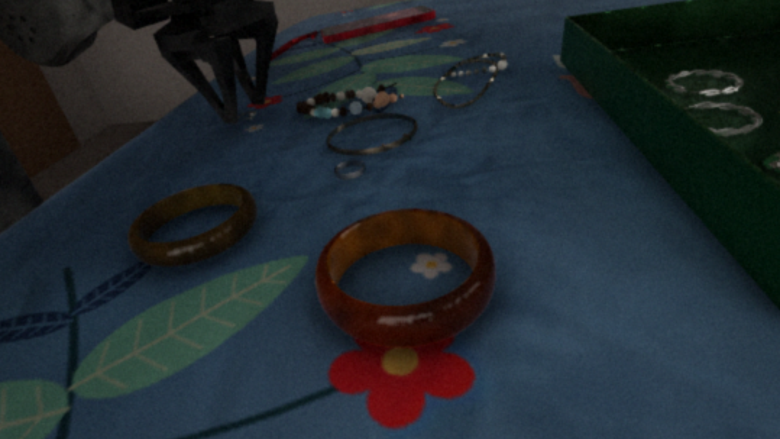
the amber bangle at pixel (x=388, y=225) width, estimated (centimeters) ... 7
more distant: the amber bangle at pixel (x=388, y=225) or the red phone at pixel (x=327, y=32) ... red phone
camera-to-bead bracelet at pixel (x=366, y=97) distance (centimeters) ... 39
